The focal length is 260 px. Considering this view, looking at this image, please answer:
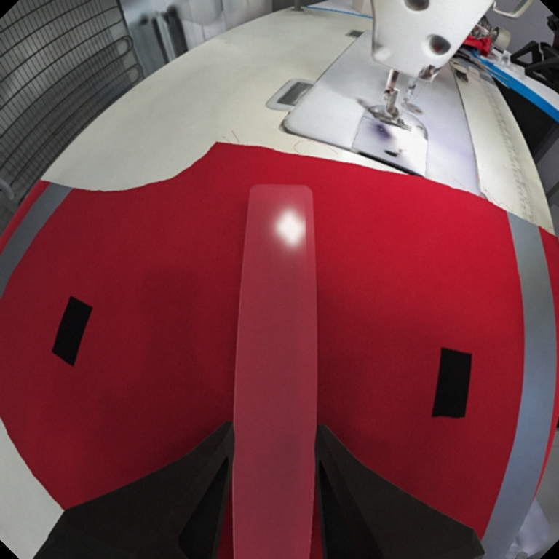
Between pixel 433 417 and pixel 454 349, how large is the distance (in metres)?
0.041

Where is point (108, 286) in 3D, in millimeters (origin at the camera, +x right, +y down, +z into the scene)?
(-107, 4, 142)

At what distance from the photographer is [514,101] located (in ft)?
2.818

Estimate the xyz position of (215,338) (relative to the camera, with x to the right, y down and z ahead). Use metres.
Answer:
(-0.033, 0.031, 0.131)

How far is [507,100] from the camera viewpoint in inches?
34.87

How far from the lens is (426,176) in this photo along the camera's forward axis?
173 millimetres

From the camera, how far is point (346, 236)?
153 mm

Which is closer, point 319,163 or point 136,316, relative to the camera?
point 136,316

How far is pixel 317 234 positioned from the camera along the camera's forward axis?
0.153m

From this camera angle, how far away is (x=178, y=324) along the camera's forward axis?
133 millimetres

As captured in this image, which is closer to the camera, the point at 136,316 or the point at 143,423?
the point at 143,423

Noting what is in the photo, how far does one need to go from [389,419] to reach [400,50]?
0.230 metres

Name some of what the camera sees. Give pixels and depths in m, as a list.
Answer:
- translucent pink strip (278,274): 0.121 m
- sewing machine slide plate (394,142): 0.187 m
- white sewing machine (423,96): 0.228 m

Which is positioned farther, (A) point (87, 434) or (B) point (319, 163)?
(B) point (319, 163)

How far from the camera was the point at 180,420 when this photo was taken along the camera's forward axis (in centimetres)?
11.4

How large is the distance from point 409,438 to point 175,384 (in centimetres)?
12.6

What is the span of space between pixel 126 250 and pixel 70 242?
0.200 ft

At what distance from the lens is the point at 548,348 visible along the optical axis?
121 mm
